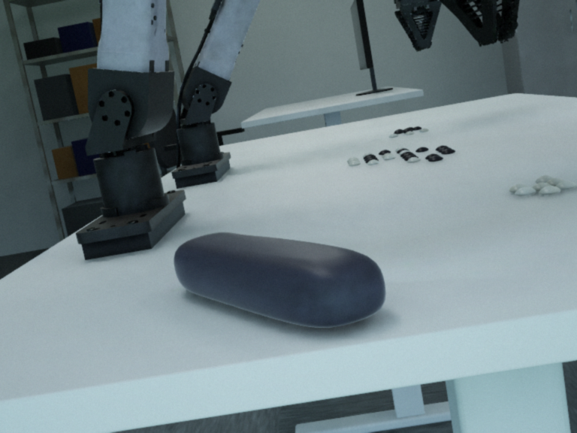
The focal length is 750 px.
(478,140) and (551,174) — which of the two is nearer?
(551,174)

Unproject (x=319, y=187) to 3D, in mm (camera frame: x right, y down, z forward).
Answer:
(36, -34, 881)

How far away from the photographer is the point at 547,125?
1079 millimetres

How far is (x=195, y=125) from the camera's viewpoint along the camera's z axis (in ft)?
3.918

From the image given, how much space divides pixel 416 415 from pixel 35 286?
1462 millimetres

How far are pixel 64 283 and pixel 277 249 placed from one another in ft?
0.851

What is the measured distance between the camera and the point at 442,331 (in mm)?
349

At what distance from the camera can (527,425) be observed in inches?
19.68

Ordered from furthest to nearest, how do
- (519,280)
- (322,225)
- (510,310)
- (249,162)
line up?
(249,162) > (322,225) > (519,280) > (510,310)

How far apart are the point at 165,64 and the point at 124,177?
12.1cm

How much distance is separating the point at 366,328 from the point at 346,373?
0.027m

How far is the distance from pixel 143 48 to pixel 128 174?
0.123 m

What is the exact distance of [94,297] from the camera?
54.1 cm

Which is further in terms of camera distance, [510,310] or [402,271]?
[402,271]

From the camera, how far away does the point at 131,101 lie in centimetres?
71.3

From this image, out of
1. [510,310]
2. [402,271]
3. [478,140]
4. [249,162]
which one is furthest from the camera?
[249,162]

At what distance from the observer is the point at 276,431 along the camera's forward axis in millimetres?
2014

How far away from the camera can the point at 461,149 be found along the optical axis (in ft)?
3.261

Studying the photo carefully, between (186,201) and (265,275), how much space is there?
591 mm

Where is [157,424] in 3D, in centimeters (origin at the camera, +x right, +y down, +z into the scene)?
(-6.3, 10.0, 36.2)

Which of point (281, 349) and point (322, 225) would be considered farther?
point (322, 225)

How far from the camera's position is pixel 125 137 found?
2.357 ft

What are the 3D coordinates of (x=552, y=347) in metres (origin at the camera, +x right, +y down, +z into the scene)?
(0.122, 0.061, 0.349)
